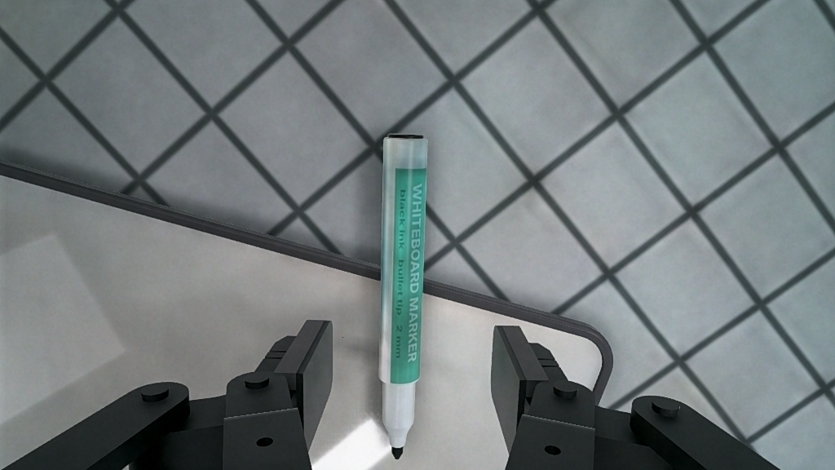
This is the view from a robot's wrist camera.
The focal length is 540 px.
In the gripper's forward direction, the gap from the tips to the marker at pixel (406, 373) measures 3.7 centimeters.
Between the spot at pixel (798, 275) and the spot at pixel (575, 271), my fingertips are closest to the spot at pixel (575, 271).
To line up with the spot at pixel (139, 272), the gripper must shift left.
The horizontal and vertical correction to target the marker is 0.3 centimeters to the left and 2.2 centimeters down.
The forward distance from the fingertips along the gripper's axis to the spot at pixel (139, 272) is 5.3 centimeters.
In the gripper's frame, the spot at pixel (139, 272) sits relative to its pointing line, up or down, at 1.1 centimeters up.
